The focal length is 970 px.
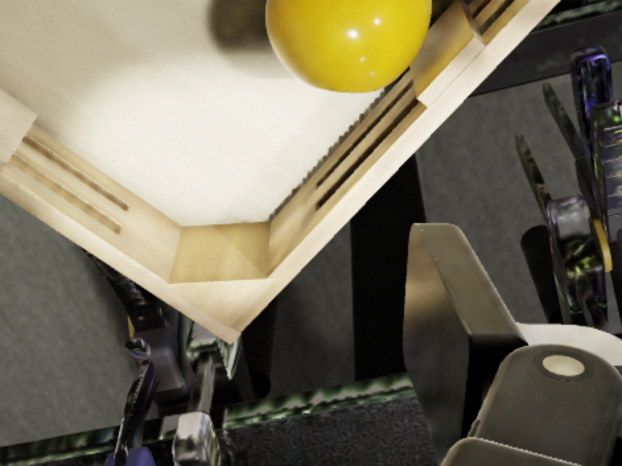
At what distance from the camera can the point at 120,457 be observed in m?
0.416

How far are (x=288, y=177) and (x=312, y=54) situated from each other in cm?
9.2

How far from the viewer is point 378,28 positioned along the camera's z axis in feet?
1.144

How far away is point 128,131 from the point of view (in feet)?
1.400

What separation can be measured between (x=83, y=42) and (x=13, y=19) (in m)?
0.031

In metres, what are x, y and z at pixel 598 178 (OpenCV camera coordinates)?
(0.129, -0.024, 0.446)

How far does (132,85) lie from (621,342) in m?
0.333

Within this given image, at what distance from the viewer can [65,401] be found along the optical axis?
4.789ft

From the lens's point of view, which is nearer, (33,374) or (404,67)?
(404,67)

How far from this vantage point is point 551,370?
0.315ft

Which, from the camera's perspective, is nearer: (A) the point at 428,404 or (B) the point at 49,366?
(A) the point at 428,404

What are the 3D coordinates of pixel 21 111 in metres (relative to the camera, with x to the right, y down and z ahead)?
(-0.126, -0.053, 0.416)

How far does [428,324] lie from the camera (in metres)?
0.126

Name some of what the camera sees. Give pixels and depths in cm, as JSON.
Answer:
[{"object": "yellow sphere", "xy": [380, 13], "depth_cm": 34.8}]

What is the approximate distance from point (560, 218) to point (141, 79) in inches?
8.06

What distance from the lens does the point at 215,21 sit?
0.402 m

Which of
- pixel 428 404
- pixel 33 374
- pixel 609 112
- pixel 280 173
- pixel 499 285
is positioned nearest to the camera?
pixel 428 404

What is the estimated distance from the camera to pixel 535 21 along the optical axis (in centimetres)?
35.1
